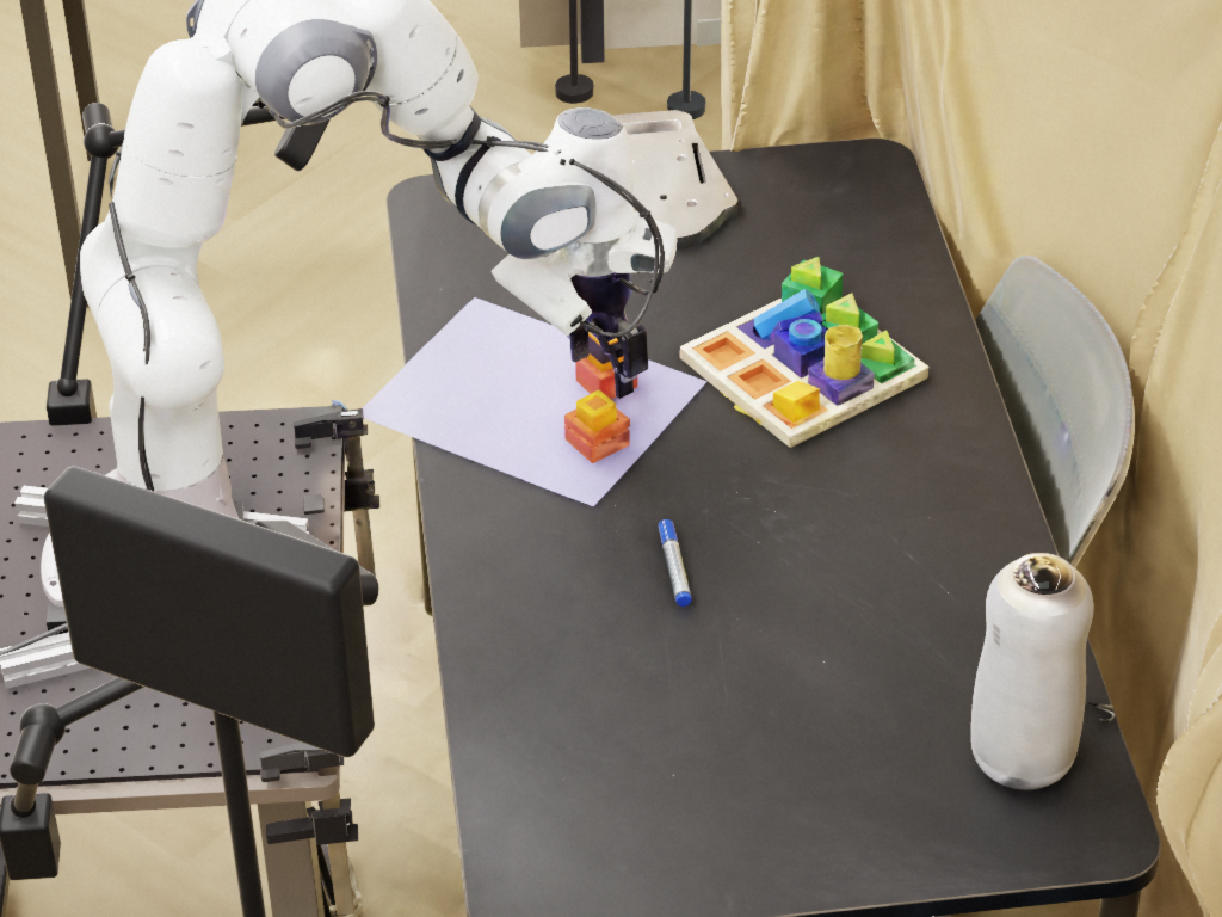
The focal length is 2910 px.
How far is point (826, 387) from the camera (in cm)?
339.2
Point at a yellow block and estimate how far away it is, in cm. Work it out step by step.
Pixel: (787, 401)
Edge pixels: (777, 410), (819, 389)
Apparent span = √((819 − 777)² + (410 − 389)²) = 47 px
Actual span ≈ 5.7 cm
Depth = focal length × actual span ÷ apparent span = 2910 × 5.7 ÷ 47 = 352.9 cm
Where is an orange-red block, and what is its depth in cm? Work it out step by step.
Pixel: (574, 441)
Edge pixels: (568, 442), (626, 447)
Apparent span = √((626 − 568)² + (447 − 442)²) = 58 px
Actual span ≈ 6.8 cm
Depth = focal length × actual span ÷ apparent span = 2910 × 6.8 ÷ 58 = 341.2 cm
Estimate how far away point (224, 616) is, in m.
2.033
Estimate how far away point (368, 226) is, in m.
4.925
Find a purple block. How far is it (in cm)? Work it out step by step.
Pixel: (850, 388)
Edge pixels: (807, 380), (873, 386)
Apparent span = √((873 − 807)² + (386 − 380)²) = 66 px
Actual span ≈ 7.7 cm
Depth = focal length × actual span ÷ apparent span = 2910 × 7.7 ÷ 66 = 339.5 cm
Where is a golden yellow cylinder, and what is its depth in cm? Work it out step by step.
Pixel: (850, 346)
Edge pixels: (843, 324), (843, 379)
Apparent span = 379 − 324 = 55 px
Actual span ≈ 6.4 cm
Depth = focal length × actual span ÷ apparent span = 2910 × 6.4 ÷ 55 = 338.6 cm
